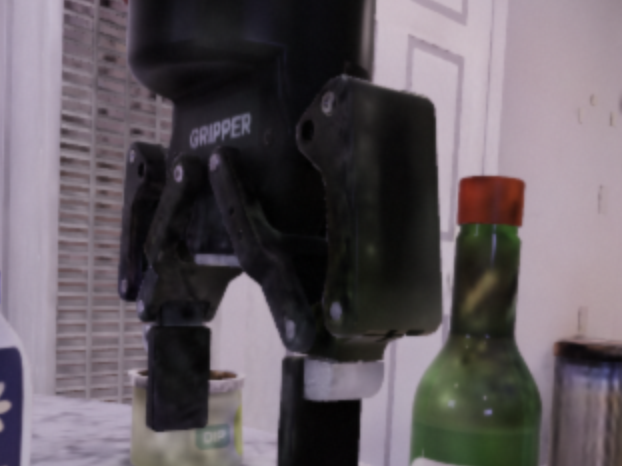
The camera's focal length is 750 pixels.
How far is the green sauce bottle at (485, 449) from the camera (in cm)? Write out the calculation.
Real size: about 4.6 cm
Edge pixels: (410, 445), (539, 453)
Size in pixels = sqrt((539 - 410)^2 + (453 - 445)^2) = 129 px
Distance = focal length * real size / size in pixels = 750 * 4.6 / 129 = 26.7 cm
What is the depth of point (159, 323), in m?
0.27
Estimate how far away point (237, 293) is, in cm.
183.3
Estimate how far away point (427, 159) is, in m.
0.18
